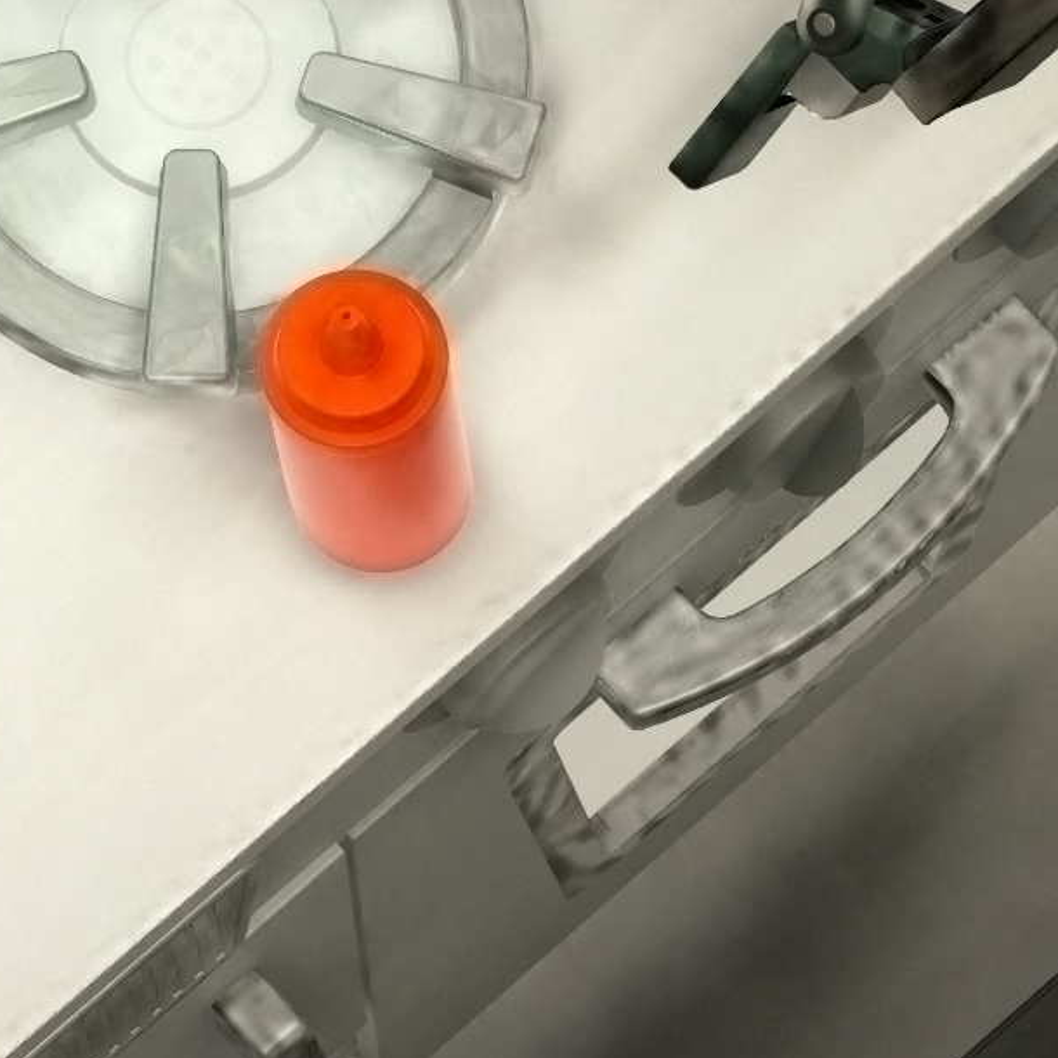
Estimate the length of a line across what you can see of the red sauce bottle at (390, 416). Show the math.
Actual size ≈ 3.5 cm
Endpoints: (276, 439), (457, 403)
Size in pixels = √((457 − 276)² + (439 − 403)²) = 185 px
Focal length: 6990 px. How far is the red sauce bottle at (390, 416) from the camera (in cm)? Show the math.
Depth = focal length × actual size / size in pixels = 6990 × 3.5 / 185 = 132.2 cm
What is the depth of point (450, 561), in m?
1.366
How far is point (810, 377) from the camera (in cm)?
140.6
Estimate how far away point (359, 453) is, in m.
1.286
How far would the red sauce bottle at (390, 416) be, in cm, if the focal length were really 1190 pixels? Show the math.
Depth = focal length × actual size / size in pixels = 1190 × 3.5 / 185 = 22.5 cm
